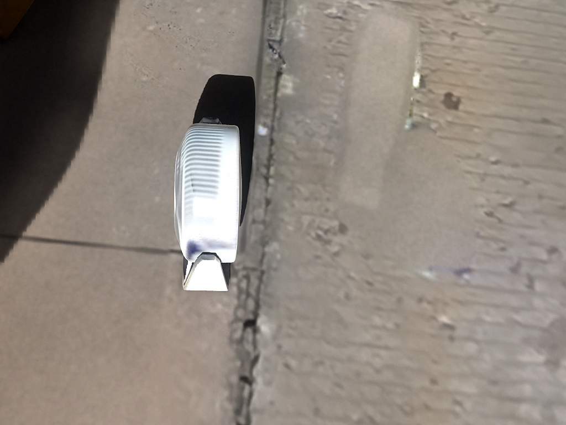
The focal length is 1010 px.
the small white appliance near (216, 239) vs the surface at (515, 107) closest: small white appliance near (216, 239)
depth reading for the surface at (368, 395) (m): 1.30
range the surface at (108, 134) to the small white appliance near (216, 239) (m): 0.31
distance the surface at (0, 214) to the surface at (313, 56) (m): 0.50
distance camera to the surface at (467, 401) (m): 1.31
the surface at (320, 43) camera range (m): 1.48
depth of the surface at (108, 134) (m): 1.40
